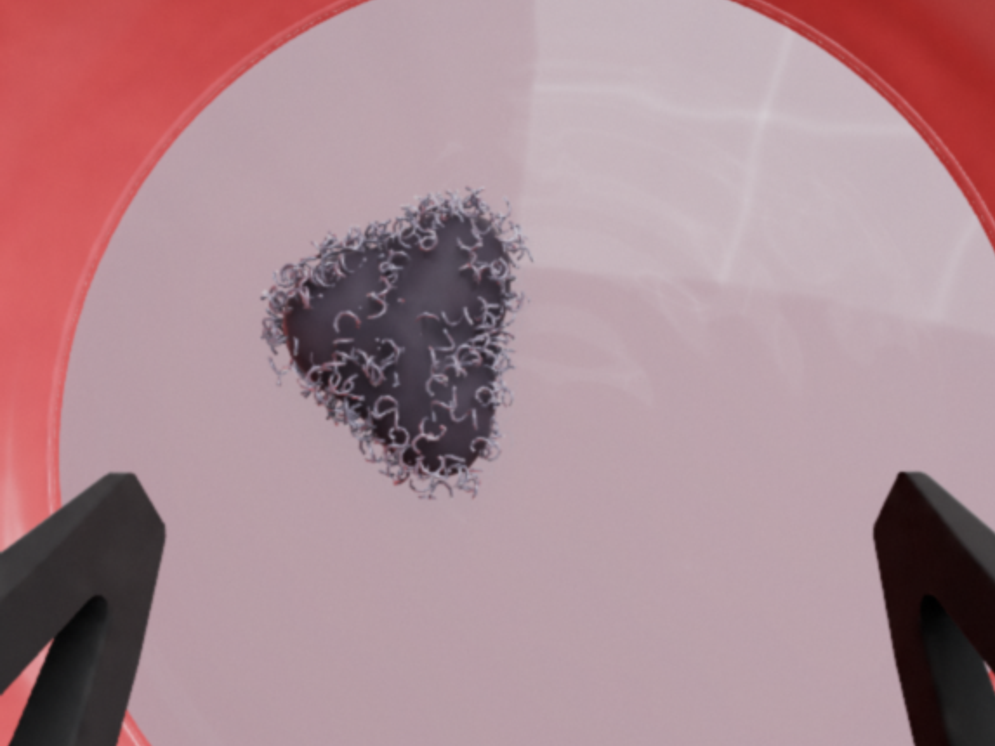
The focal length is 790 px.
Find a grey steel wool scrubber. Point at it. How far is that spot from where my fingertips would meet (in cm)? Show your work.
Where the fingertips would meet: at (518, 499), depth ≈ 10.6 cm
Grey steel wool scrubber: at (415, 349), depth ≈ 19.6 cm
Forward = object depth − fingertip depth = 19.6 − 10.6 = 9.0 cm
Right of the fingertips ≈ -3.0 cm
Down from the fingertips ≈ -2.0 cm
Total distance = √(forward² + right² + down²) = √(9.0² + (-3.0)² + (-2.0)²) = 9.7 cm
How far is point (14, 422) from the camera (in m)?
0.20
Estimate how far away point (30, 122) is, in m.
0.20
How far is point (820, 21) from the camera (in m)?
0.22
